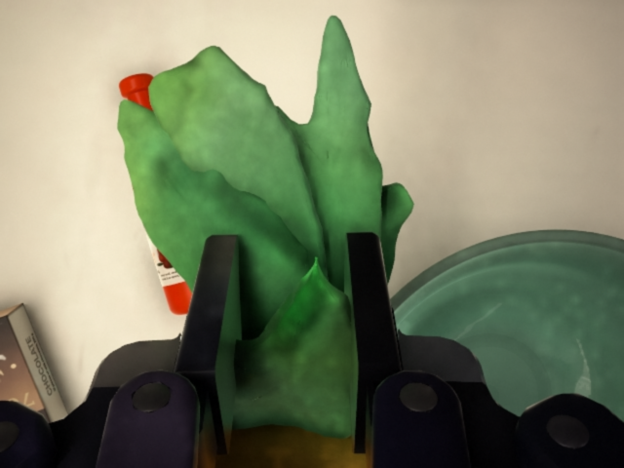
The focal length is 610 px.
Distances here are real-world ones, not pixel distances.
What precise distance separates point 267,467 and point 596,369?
0.22 meters

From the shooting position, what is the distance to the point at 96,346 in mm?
301

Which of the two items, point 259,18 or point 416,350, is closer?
point 416,350

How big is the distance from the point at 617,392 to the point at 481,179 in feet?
0.38

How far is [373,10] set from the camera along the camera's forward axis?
0.974ft

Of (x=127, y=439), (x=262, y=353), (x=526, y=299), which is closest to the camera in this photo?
(x=127, y=439)

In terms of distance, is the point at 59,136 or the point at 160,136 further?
the point at 59,136

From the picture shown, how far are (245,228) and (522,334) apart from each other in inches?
8.41

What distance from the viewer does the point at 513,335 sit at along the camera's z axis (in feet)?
0.96

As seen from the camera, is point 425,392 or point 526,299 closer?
point 425,392

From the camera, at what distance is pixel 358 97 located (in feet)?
0.41

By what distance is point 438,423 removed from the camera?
3.09 inches

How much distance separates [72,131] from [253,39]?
0.323 feet

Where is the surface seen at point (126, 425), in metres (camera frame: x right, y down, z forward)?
(-0.024, 0.025, 0.078)

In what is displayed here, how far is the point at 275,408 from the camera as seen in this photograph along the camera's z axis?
0.387ft

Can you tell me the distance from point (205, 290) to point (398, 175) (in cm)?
21.0

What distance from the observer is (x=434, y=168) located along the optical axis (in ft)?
0.99

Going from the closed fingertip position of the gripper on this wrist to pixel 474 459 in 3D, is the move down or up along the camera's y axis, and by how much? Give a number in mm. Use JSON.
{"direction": "down", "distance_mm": 20}

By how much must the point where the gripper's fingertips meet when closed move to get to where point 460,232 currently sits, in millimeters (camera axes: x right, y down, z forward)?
(77, -10, 176)

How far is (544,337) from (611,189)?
0.08 metres

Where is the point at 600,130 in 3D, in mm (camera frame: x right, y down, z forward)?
(143, -51, 302)

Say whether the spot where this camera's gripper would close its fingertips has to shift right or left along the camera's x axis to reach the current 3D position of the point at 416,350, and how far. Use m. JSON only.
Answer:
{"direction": "right", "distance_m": 0.020}

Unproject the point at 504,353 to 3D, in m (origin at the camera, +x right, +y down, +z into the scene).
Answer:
(0.093, 0.058, 0.295)

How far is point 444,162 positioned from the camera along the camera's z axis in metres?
0.30

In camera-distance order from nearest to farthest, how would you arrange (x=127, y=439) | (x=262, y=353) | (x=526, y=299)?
(x=127, y=439), (x=262, y=353), (x=526, y=299)

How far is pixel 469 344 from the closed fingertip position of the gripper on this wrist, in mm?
191

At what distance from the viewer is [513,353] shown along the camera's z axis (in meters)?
0.29
